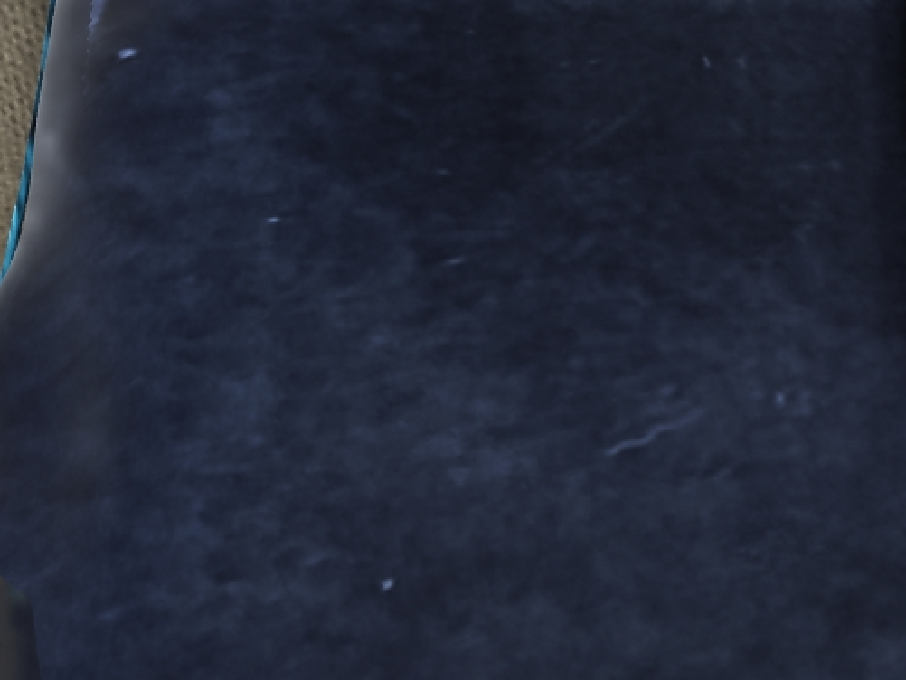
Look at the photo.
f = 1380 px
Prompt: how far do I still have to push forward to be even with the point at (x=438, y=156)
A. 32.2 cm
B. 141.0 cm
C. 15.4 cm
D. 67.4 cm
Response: C

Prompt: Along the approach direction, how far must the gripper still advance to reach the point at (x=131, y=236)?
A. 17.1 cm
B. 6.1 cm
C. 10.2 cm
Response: A

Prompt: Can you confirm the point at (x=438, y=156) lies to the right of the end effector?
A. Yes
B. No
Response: B

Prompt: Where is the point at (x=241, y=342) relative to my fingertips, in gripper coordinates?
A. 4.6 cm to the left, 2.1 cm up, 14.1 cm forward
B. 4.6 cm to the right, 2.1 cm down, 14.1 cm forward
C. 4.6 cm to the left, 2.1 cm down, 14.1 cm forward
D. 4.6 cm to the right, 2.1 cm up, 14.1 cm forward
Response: C

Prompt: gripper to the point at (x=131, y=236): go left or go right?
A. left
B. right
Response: A

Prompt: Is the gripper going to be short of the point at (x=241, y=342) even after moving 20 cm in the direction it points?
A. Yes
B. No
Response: B

